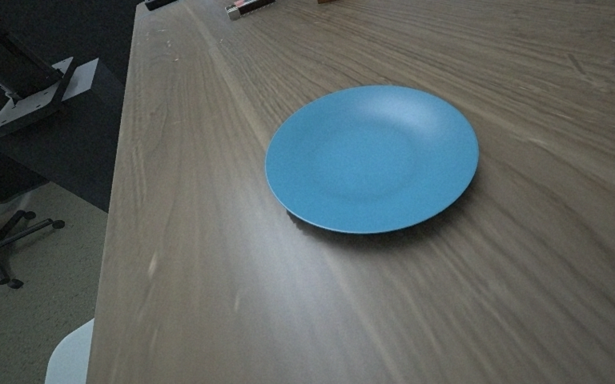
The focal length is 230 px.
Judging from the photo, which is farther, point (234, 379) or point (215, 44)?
point (215, 44)

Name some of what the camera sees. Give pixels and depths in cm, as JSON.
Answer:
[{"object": "blue round disc", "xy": [372, 137], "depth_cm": 12.6}]

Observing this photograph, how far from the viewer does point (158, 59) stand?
0.304 metres

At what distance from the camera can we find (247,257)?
10.5 cm

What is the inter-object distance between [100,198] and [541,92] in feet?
1.826

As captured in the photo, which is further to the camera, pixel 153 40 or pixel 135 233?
pixel 153 40

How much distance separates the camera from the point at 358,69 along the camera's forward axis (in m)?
0.178

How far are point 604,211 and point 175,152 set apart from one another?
22.0 cm

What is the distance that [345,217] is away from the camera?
9.2 centimetres

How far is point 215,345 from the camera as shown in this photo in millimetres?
86

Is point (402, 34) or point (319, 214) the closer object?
point (319, 214)

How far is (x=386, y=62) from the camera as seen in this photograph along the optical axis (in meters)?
0.175

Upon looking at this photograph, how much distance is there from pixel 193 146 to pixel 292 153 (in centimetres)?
8.6

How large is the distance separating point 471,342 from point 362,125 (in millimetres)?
106

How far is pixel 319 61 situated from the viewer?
200 millimetres

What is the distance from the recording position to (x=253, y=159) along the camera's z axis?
0.143 metres

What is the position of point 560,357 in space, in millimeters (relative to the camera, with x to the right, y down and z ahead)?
(70, 46, 64)

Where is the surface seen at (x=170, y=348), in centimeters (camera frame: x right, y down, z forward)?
(-5.2, 6.0, 8.9)
